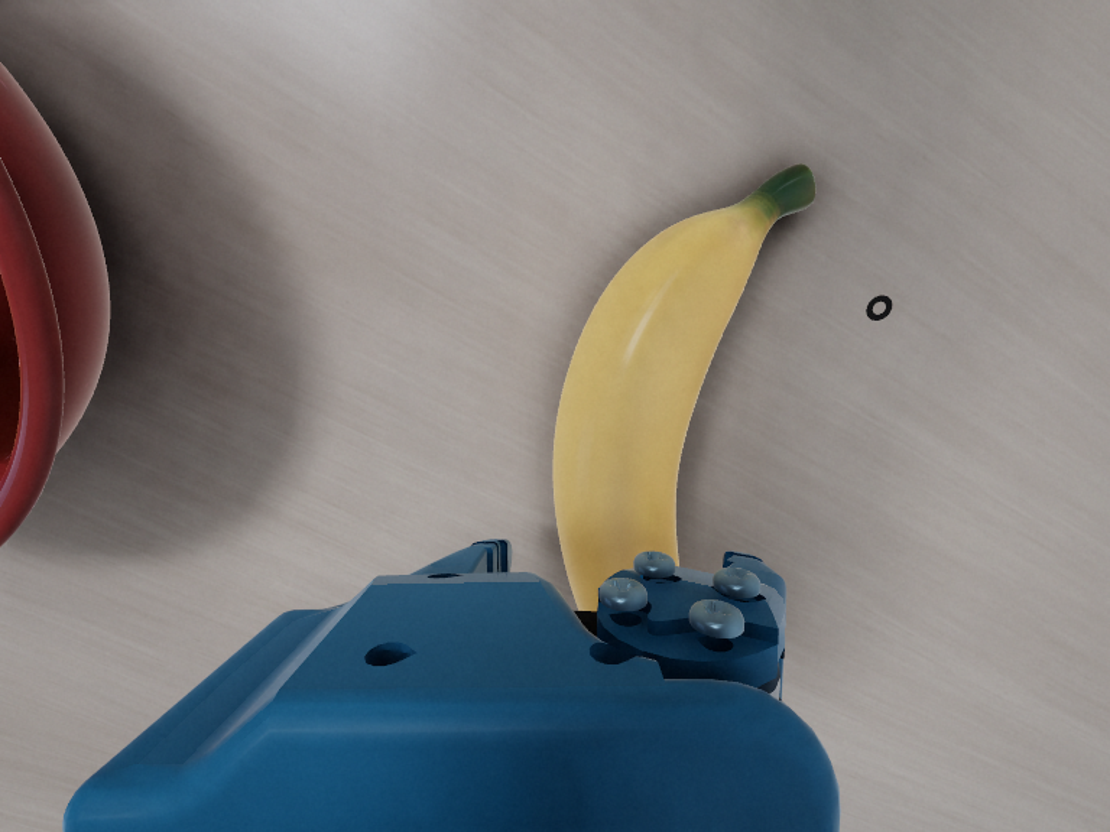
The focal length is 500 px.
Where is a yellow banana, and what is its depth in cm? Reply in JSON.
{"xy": [613, 438], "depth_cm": 11.8}
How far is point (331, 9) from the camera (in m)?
0.12
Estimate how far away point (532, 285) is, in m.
0.14
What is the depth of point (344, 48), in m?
0.12
